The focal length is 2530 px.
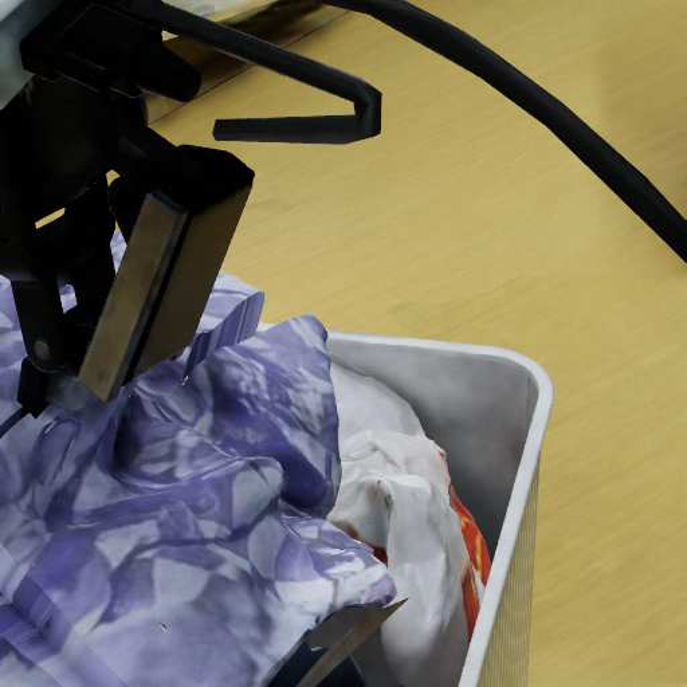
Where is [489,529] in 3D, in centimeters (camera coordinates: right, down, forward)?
(5.3, 6.7, 91.8)

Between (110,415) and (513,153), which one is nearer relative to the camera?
(110,415)

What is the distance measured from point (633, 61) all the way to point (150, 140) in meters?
0.758

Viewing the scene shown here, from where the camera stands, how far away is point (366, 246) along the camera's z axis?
120.5 centimetres

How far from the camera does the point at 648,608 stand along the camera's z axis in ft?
3.288

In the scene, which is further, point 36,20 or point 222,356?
point 222,356

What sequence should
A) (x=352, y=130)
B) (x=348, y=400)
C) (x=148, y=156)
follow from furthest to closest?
1. (x=348, y=400)
2. (x=148, y=156)
3. (x=352, y=130)

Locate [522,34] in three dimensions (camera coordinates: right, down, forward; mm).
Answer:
(95, -165, 1348)

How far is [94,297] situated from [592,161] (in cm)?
23.8

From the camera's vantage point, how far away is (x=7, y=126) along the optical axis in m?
0.598

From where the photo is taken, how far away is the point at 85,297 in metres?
0.638

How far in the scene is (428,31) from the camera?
43.2cm

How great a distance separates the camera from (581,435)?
108.7 centimetres

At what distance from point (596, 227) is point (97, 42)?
0.747 metres

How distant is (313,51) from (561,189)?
185 mm

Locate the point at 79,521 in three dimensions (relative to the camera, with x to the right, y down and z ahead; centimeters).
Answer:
(-6.6, 4.5, 63.7)

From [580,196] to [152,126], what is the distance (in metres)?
0.227

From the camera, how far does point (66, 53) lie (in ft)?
1.583

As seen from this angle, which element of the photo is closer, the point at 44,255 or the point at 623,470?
the point at 44,255

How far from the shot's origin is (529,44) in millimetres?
1339

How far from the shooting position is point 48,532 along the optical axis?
62.6 centimetres

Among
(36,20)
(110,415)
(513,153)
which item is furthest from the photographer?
(513,153)

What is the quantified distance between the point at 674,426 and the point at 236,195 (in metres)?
0.526
